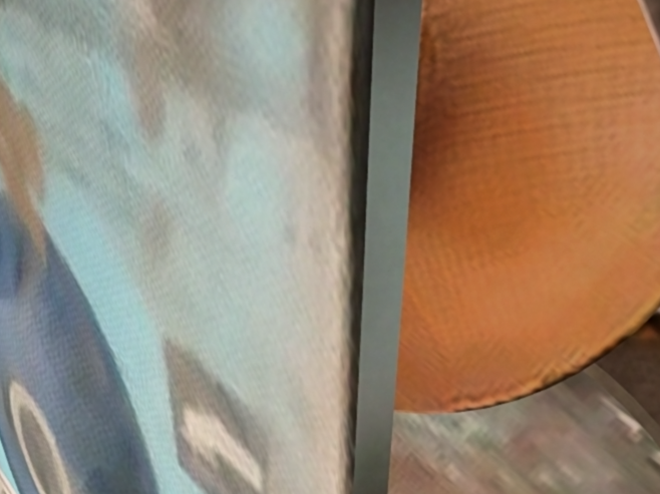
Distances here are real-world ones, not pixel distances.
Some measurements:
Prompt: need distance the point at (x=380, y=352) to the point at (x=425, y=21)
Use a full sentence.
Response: In the real scene, the point at (x=380, y=352) and the point at (x=425, y=21) are separated by 81 mm, point to point.

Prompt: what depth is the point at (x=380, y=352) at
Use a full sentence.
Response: Along the camera's viewing axis, the point at (x=380, y=352) is 70 mm out.

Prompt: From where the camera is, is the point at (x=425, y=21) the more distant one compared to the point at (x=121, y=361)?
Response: Yes.

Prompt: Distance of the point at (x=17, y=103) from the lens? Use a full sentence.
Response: The picture puts the point at (x=17, y=103) at a depth of 123 mm.

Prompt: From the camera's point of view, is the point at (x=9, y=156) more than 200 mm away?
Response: No.

